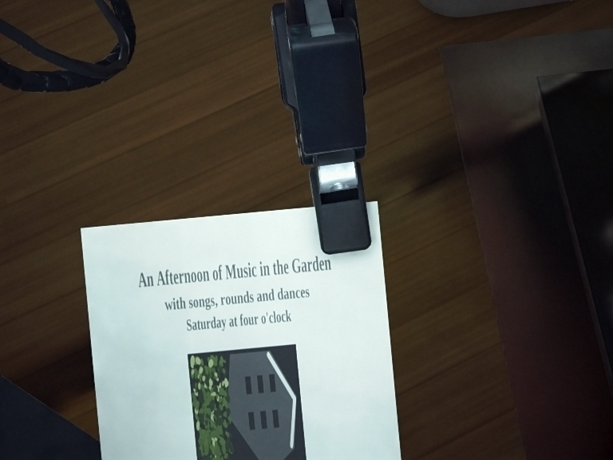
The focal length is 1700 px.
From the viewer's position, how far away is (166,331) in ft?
2.38

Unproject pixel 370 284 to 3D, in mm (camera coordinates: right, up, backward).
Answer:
(28, -23, -728)

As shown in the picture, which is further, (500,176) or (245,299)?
(500,176)

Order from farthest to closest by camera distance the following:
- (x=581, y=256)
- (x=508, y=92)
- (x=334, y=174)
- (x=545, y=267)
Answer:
1. (x=508, y=92)
2. (x=545, y=267)
3. (x=581, y=256)
4. (x=334, y=174)

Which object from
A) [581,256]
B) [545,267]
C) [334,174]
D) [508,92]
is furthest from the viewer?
[508,92]

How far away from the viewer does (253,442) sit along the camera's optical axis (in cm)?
72.7

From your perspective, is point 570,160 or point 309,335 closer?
point 309,335

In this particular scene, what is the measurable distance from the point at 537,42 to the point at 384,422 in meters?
0.91

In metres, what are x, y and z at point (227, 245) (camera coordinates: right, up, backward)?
(-0.034, -0.007, -0.727)

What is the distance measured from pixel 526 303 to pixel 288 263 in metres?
0.70

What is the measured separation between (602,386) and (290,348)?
2.210ft

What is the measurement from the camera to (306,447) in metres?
0.73

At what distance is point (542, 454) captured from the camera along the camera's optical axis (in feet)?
4.32

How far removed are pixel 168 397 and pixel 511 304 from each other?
28.09 inches

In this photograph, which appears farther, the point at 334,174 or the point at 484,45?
the point at 484,45

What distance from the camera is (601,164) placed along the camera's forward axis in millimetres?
1371

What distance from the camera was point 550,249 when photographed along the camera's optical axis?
143.4 cm

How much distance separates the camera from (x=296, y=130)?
0.73 m

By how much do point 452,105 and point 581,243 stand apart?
25.8 cm

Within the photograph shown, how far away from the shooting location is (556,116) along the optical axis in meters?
1.40

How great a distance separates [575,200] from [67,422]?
63.0cm

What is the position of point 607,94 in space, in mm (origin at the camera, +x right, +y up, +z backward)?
(251, 113, -1416)

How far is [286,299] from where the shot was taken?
0.73 m
